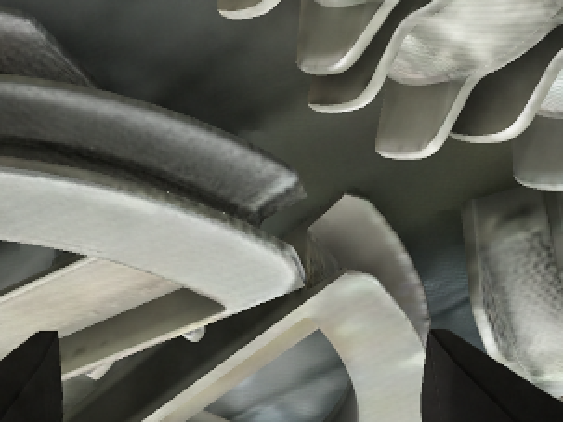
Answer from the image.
### am i right that point (547, 19) is further from camera than point (119, 277)
Reply YES or NO.
NO

### Quick one: depth of point (333, 290) (cm)?
approx. 36.7 centimetres

### So how far away from us is point (157, 158) in this picture (cm)?
approx. 31.8 centimetres

### What's the depth to point (294, 171) (cm)?
approx. 32.5 centimetres

### How much distance separates the camera from point (90, 406) (cm)?
approx. 47.6 centimetres

